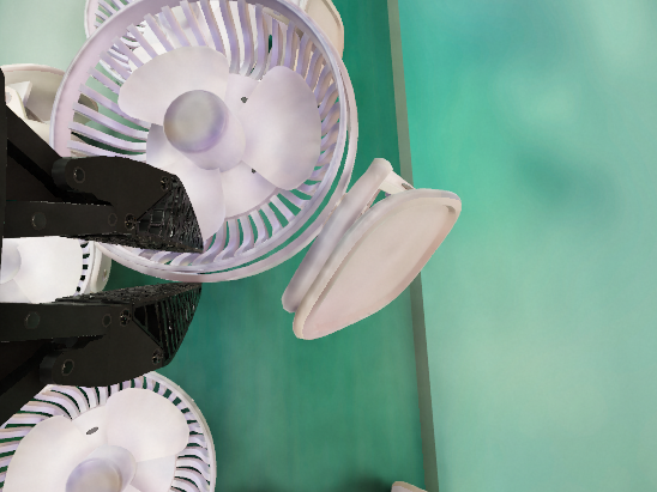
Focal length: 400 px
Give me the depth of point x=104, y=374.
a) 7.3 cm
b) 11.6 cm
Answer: b) 11.6 cm
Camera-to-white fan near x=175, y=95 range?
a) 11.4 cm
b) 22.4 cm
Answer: b) 22.4 cm
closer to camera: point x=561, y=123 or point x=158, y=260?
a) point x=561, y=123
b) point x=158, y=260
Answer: b) point x=158, y=260
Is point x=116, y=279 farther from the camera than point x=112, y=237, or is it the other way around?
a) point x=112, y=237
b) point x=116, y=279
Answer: b) point x=116, y=279
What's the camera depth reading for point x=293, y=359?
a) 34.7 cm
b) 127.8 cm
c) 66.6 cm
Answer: a) 34.7 cm
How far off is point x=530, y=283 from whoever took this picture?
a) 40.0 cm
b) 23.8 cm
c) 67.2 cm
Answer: a) 40.0 cm
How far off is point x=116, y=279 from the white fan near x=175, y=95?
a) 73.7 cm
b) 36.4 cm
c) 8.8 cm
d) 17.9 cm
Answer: d) 17.9 cm
